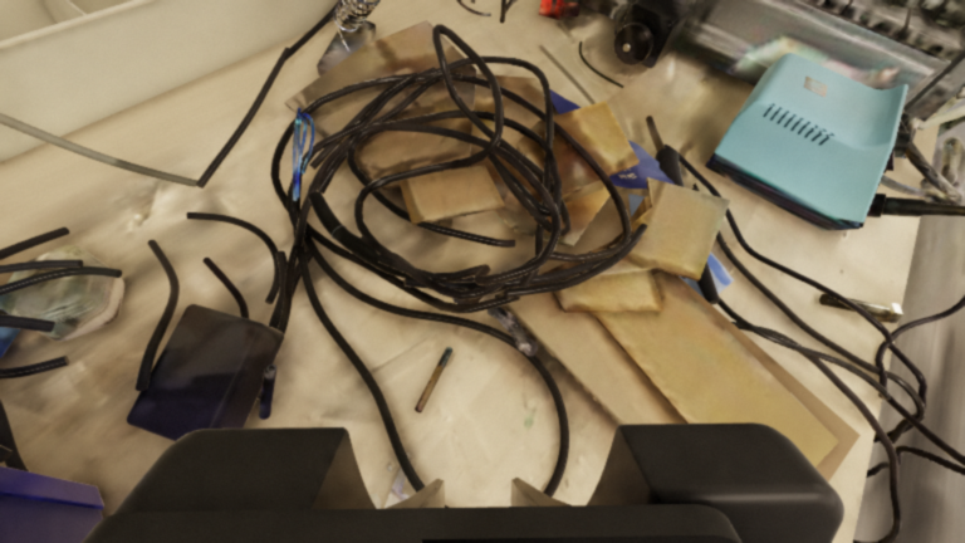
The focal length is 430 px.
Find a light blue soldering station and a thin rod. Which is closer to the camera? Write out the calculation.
Light blue soldering station: pixel (824, 150), depth ≈ 36.0 cm
Thin rod: pixel (429, 391), depth ≈ 27.3 cm
Compare the depths: 27.3 < 36.0
Answer: thin rod
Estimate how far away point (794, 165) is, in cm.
38.1
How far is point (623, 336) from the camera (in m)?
0.281
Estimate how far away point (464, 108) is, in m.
0.327
